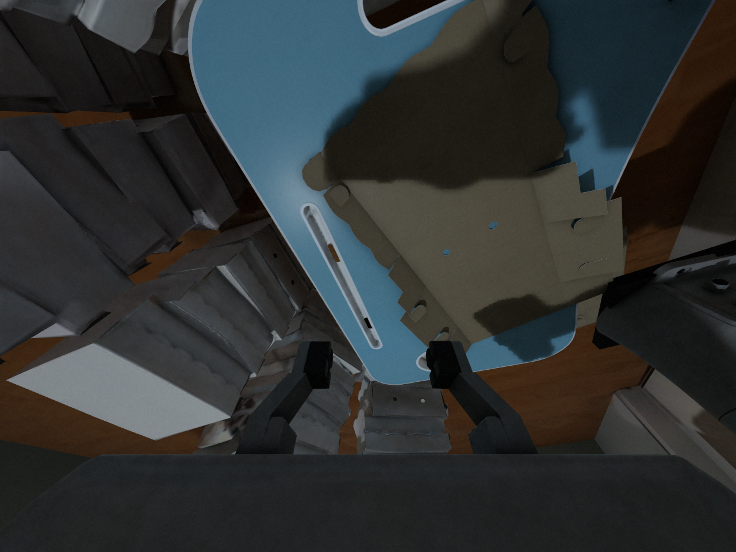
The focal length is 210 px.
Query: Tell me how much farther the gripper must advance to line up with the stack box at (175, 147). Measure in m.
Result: Roughly 0.260 meters
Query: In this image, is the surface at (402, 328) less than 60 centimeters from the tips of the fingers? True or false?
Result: True
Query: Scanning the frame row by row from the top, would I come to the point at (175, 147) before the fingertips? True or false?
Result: True
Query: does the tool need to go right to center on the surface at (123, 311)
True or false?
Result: False
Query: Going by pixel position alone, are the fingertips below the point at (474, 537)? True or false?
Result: False
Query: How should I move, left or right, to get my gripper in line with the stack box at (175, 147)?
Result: Left
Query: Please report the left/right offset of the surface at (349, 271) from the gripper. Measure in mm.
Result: Left by 32 millimeters
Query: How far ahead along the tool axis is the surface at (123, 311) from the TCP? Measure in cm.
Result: Roughly 11.1 centimeters
